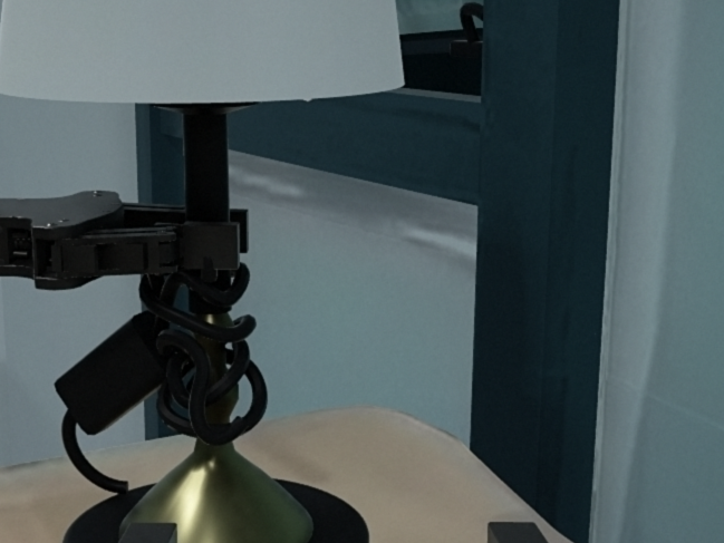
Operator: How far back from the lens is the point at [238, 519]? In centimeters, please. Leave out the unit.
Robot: 52.9
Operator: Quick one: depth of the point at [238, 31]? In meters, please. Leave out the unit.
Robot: 0.435
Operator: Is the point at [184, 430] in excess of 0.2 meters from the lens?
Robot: Yes.
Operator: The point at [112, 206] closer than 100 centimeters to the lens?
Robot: Yes.
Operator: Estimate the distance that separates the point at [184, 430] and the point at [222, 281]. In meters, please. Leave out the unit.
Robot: 0.063
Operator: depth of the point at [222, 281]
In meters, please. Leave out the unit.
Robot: 0.527
